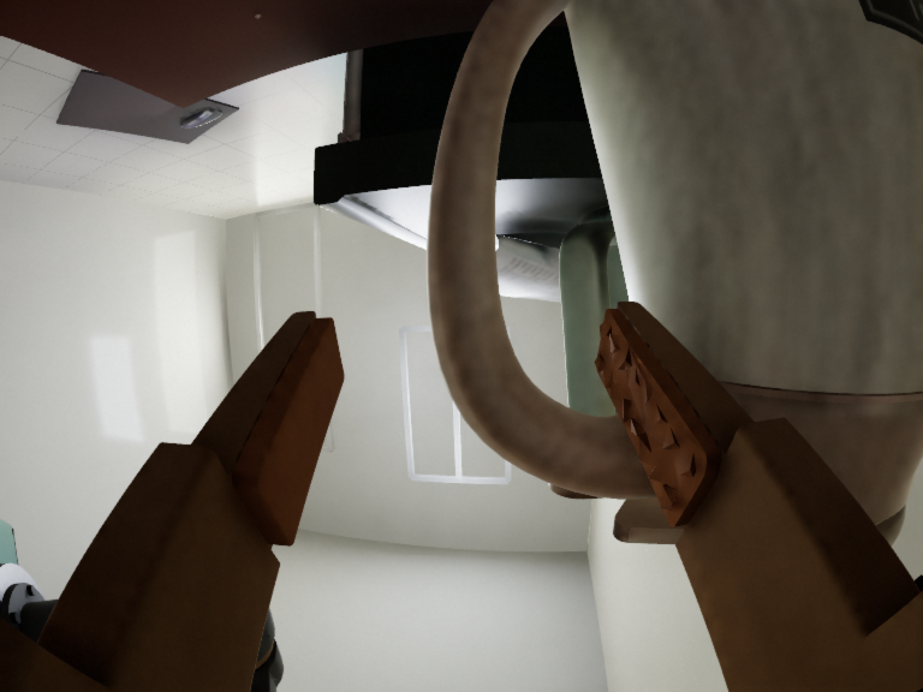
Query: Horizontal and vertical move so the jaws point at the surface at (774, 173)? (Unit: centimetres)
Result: 6.1 centimetres right, 3.3 centimetres up
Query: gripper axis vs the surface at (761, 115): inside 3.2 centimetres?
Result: Nope
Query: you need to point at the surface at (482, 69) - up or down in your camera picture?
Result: Up
